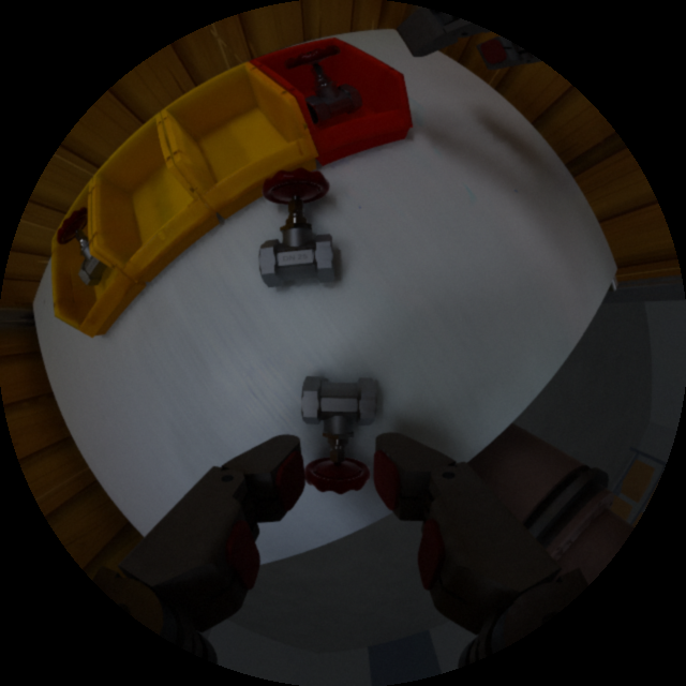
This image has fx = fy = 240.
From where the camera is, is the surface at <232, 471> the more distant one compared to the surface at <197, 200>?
No
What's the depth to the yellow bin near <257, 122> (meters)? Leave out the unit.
0.199
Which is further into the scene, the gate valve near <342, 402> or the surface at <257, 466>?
gate valve near <342, 402>
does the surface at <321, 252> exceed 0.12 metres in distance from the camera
Yes
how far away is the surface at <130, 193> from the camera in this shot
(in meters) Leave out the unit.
0.193
